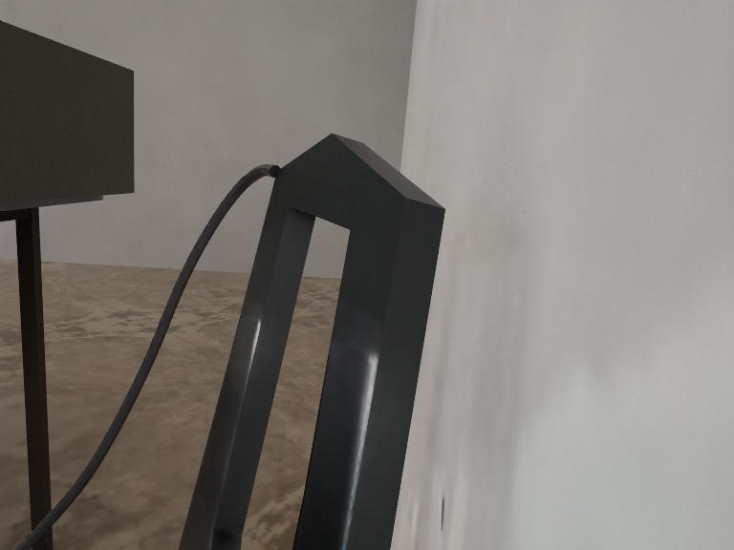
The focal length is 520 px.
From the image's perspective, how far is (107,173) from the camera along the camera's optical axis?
82.0 centimetres

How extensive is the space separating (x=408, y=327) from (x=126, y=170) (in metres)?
0.79

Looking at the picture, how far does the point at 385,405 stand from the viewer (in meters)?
0.24

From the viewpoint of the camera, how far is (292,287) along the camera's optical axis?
0.36 metres

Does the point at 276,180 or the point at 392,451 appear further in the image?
the point at 276,180

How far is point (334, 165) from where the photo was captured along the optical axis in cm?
30.6

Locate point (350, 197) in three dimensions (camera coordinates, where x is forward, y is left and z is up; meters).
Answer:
(0.285, 0.009, 0.043)

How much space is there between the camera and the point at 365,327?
0.25m

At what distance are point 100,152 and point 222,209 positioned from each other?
46.2 cm

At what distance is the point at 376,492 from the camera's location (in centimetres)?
23.5

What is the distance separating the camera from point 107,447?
0.45 m

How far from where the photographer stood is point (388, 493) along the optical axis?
0.24 m

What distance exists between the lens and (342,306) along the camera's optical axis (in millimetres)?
271

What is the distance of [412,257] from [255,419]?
0.649ft

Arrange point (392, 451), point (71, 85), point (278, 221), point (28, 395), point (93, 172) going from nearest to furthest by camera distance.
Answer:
point (392, 451) < point (278, 221) < point (71, 85) < point (93, 172) < point (28, 395)

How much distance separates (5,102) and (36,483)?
0.71 metres

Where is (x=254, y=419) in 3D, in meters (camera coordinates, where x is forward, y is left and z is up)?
(0.370, 0.080, -0.104)

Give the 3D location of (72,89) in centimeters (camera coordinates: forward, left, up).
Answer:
(71.4, 40.8, 25.7)

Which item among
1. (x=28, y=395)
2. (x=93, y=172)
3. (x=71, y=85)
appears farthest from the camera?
(x=28, y=395)

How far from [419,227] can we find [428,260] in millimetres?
16

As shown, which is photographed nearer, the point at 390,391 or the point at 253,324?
the point at 390,391

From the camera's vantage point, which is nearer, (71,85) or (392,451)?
(392,451)

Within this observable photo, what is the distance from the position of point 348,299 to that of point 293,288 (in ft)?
0.35
